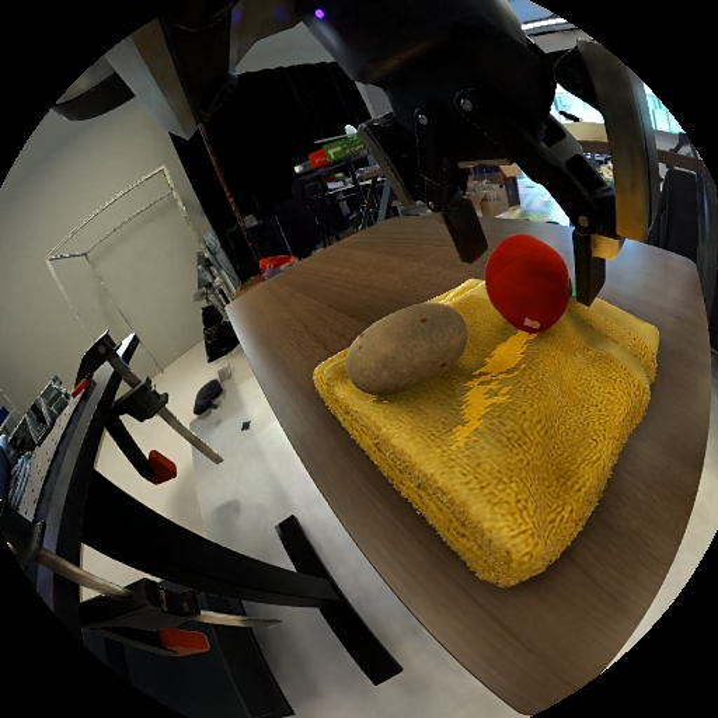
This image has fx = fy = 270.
What's the depth to the tan potato toy at (391, 344)? Measure in cm. Format: JSON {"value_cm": 11.2}
Distance of pixel (533, 283) from the lens? Measure in cm. Format: JSON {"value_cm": 10.7}
Find the depth of pixel (373, 442). Measure in cm. Format: JSON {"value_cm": 13.3}
How much further from the camera does pixel (166, 415) appear to be than pixel (488, 278)? Measure in cm. Format: JSON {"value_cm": 17.2}
If you measured from the camera, would the red tomato plush at (536, 271) or pixel (377, 661) be closer? Format: JSON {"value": "red tomato plush at (536, 271)"}
Could you estimate how far pixel (505, 467) is from the camera? Measure in cm. Format: JSON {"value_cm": 7.4}
How far away from the viewer does pixel (414, 519) sit? Measure in cm. Format: JSON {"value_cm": 10.4}
